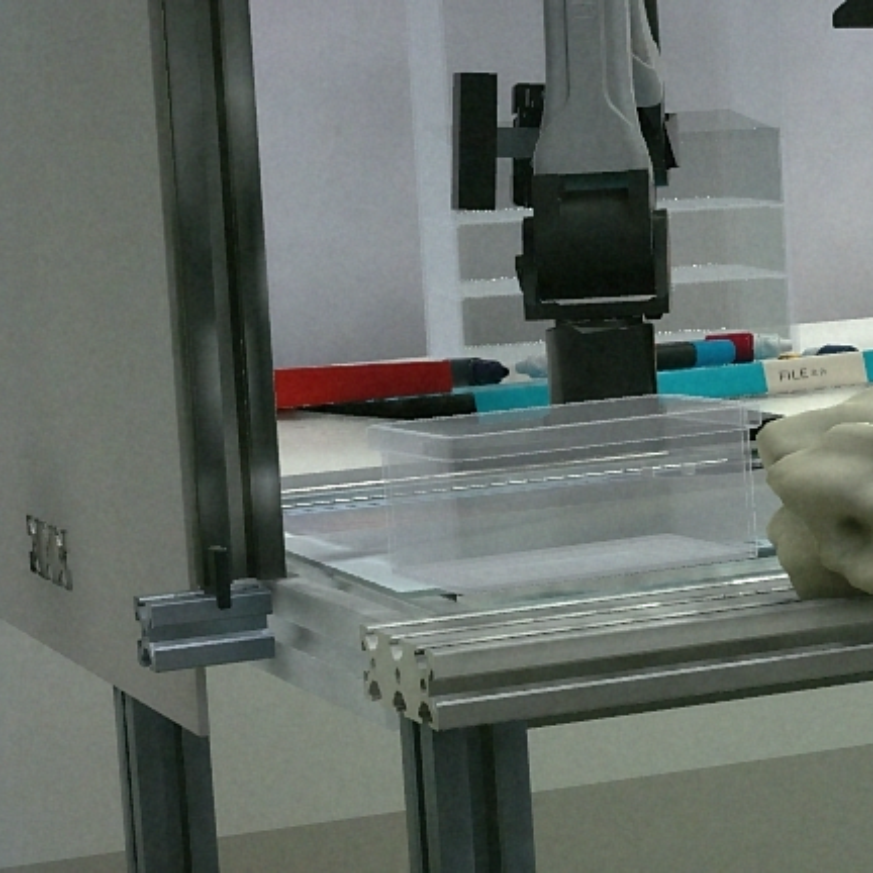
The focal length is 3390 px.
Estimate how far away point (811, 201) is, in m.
2.77
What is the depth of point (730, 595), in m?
1.37
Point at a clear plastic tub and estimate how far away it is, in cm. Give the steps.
Pixel: (673, 502)
Endpoints: (386, 513), (751, 474)
Size in pixels = sqrt((751 - 386)**2 + (513 - 474)**2) = 367 px
Actual size ~ 15.2 cm
Depth = focal length * actual size / size in pixels = 3390 * 15.2 / 367 = 140.4 cm
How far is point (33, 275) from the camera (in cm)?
169.8
